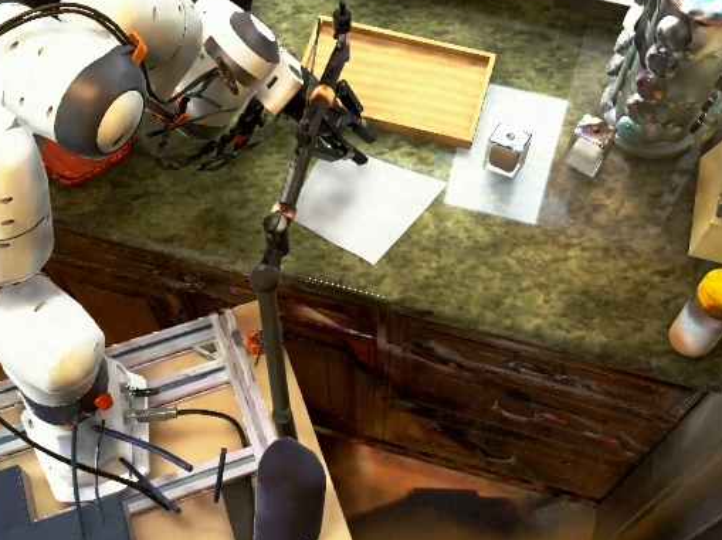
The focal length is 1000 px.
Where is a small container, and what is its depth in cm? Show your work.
Position in the image: (578, 158)
Endpoints: (569, 145), (606, 157)
Span in pixels = √((606 − 569)² + (157 − 145)²) = 39 px
Actual span ≈ 6.1 cm
Distance from the camera = focal length × actual span ÷ span in pixels = 1000 × 6.1 ÷ 39 = 156.4 cm
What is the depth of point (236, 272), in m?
1.60
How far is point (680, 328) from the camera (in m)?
1.42
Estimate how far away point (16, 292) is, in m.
1.15
